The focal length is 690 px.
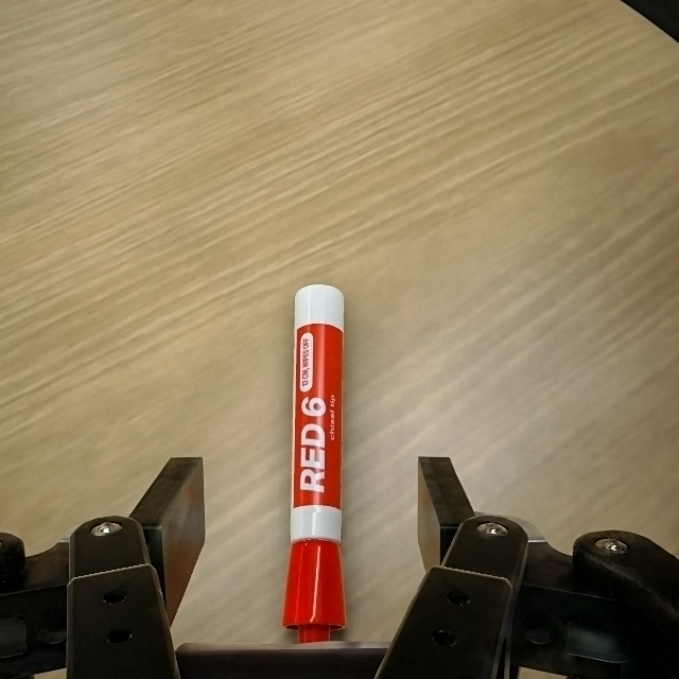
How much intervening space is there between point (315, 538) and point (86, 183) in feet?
0.611

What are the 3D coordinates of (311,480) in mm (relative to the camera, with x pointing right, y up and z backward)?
(-9, -44, -219)

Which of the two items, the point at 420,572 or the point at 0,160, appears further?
the point at 0,160

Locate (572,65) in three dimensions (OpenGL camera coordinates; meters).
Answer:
(0.112, 0.132, -0.335)

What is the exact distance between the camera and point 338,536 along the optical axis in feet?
0.708

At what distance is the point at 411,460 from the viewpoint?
24.0 centimetres

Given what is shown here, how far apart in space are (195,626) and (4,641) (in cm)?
11.0

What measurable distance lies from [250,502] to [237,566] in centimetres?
2.1

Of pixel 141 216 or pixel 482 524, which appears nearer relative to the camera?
pixel 482 524

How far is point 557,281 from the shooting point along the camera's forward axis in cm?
27.5

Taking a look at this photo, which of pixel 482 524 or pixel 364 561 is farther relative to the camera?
pixel 364 561

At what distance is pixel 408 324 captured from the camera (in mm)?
266

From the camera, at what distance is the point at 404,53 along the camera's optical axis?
1.113ft

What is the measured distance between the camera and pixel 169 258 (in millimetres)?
281

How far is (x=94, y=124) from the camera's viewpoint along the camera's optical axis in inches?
12.46

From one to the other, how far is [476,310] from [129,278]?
0.451ft

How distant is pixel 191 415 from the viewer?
24.8cm
